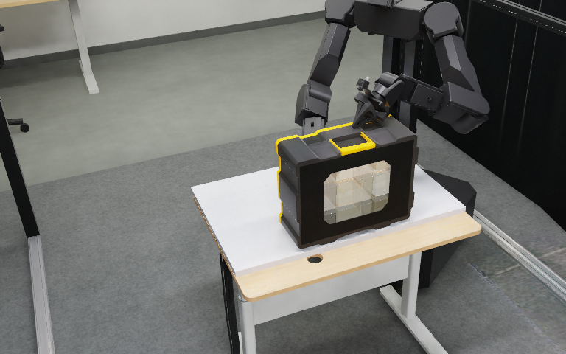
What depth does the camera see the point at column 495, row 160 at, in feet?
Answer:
~10.9 ft
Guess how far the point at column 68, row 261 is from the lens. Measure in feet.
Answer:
~9.5 ft
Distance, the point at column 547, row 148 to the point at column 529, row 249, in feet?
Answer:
~1.6 ft
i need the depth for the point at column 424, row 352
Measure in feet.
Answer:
~7.7 ft
